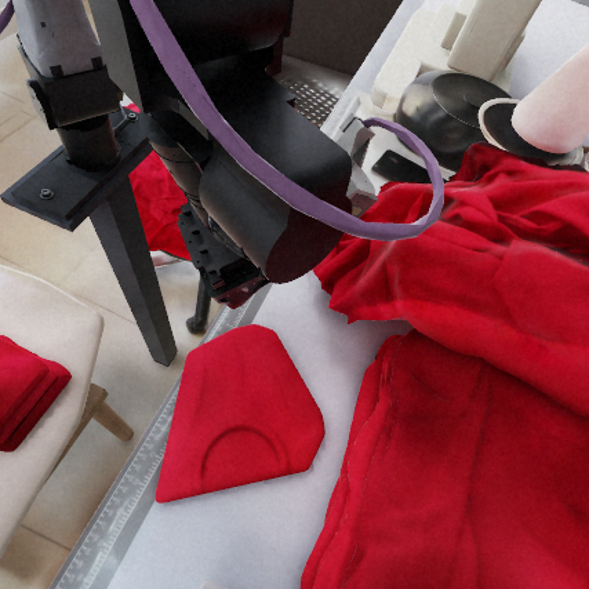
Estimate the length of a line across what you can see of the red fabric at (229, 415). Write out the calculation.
Actual size ≈ 15.1 cm
Opposite edges: (212, 339), (245, 485)
Size in the image = √((245 − 212)² + (485 − 339)²) = 150 px
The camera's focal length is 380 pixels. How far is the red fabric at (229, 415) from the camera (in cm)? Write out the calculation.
Depth = focal length × actual size / size in the image = 380 × 15.1 / 150 = 38.3 cm
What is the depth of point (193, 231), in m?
0.300
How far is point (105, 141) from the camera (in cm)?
47.4
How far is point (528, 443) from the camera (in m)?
0.351
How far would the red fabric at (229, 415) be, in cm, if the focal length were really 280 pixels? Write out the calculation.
Depth = focal length × actual size / size in the image = 280 × 15.1 / 150 = 28.2 cm
